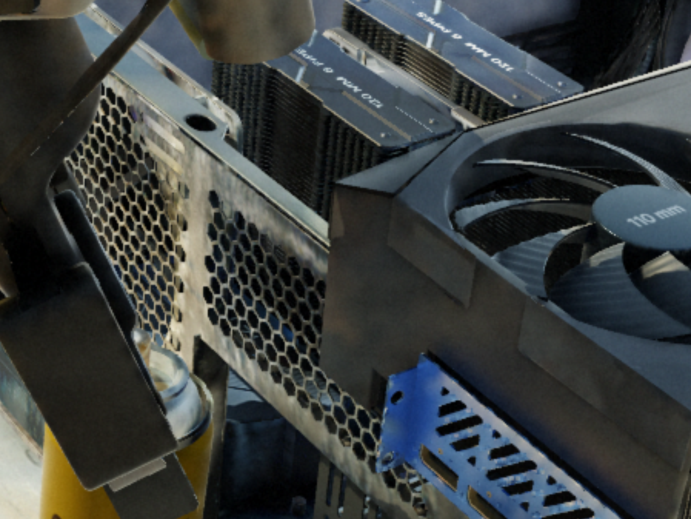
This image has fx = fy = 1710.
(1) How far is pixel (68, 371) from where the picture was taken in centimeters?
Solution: 42.2
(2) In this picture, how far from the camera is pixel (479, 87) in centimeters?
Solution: 72.2
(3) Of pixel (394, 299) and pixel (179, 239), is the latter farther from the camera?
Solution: Yes
